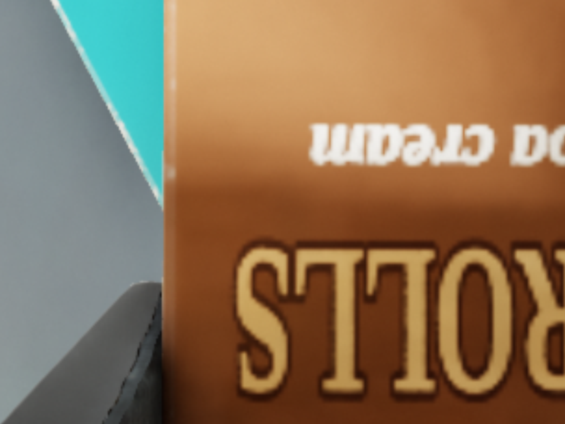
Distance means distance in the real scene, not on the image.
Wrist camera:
Query: What's the straight distance from point (157, 251) over to point (105, 183)? Answer in a sentence.
Result: The distance of point (157, 251) from point (105, 183) is about 1.7 centimetres.
Query: Estimate the real-world distance between point (69, 108) and point (409, 155). Answer in a sentence.
Result: The distance of point (69, 108) from point (409, 155) is about 14.8 centimetres.
Query: Answer this for the image: point (499, 19) closer to the camera than point (105, 183)? Yes or no?
Result: yes
Query: Which of point (292, 67) and point (69, 108) is the camera farther from? Answer in a sentence.
Result: Of the pair point (292, 67) and point (69, 108), the one farther out is point (69, 108).
Query: Of point (157, 251) and point (396, 138), which has the smaller depth? Answer in a sentence.
Result: Of point (157, 251) and point (396, 138), the lower depth value goes to point (396, 138).
Query: Please tell me the depth of point (409, 155) as seen from the camera. Answer in a sentence.
Result: In this image, the depth of point (409, 155) is roughly 9.2 centimetres.
